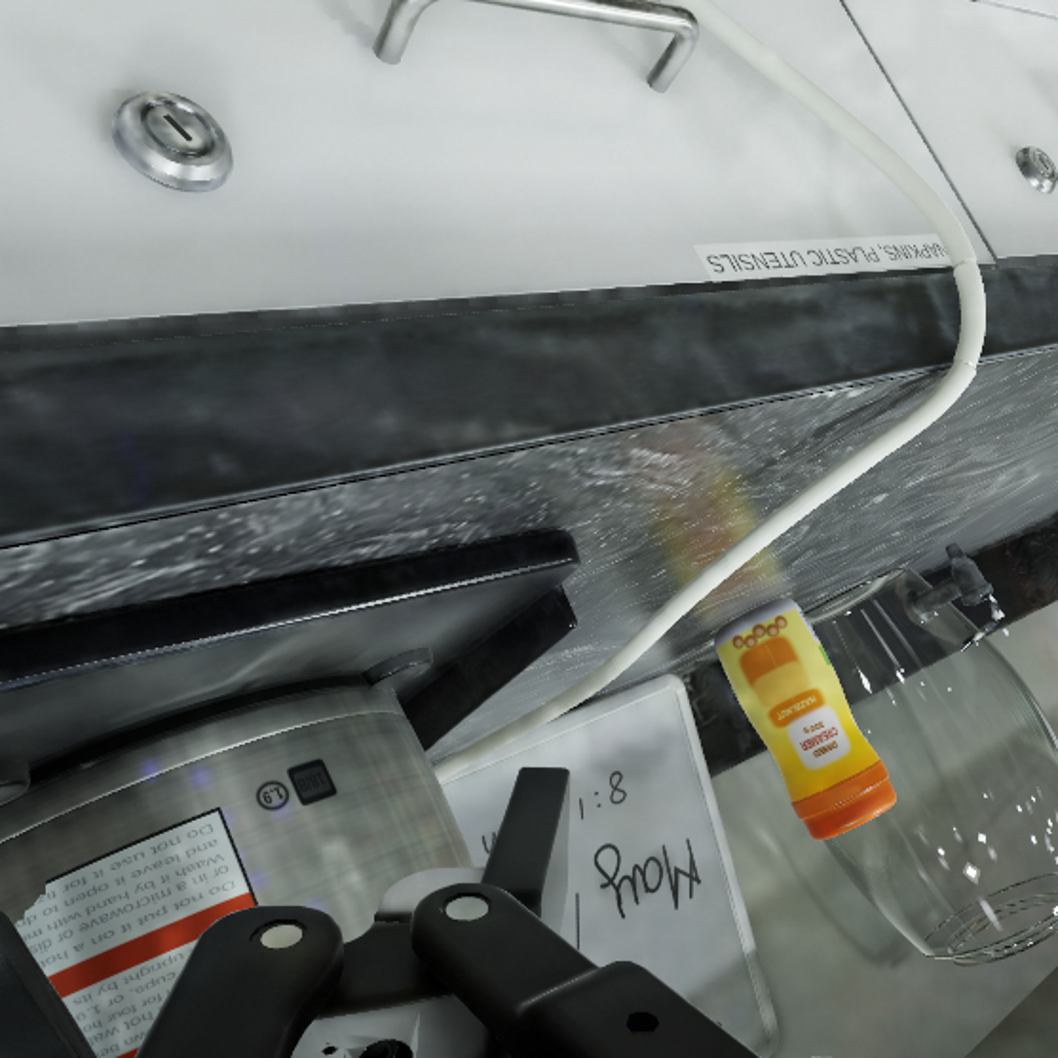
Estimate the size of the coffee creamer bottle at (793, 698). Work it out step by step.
Real size ≈ 13.6 cm
Edge pixels: (749, 611), (836, 782)
Size in the image = √((836 - 749)² + (782 - 611)²) = 192 px
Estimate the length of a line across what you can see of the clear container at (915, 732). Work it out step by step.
Real size ≈ 35.5 cm
Edge pixels: (852, 587), (1012, 955)
Size in the image = √((1012 - 852)² + (955 - 587)²) = 401 px
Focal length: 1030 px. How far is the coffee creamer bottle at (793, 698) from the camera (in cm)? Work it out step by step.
Depth = focal length × real size / size in the image = 1030 × 13.6 / 192 = 73.0 cm
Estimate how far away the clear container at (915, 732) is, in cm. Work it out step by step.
Depth = focal length × real size / size in the image = 1030 × 35.5 / 401 = 91.2 cm
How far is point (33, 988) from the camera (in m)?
0.203
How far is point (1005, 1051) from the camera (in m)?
0.994
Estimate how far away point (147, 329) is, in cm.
21.8
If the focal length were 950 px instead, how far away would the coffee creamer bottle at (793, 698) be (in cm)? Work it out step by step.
Depth = focal length × real size / size in the image = 950 × 13.6 / 192 = 67.3 cm
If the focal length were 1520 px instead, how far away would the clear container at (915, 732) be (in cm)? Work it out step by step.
Depth = focal length × real size / size in the image = 1520 × 35.5 / 401 = 134.6 cm
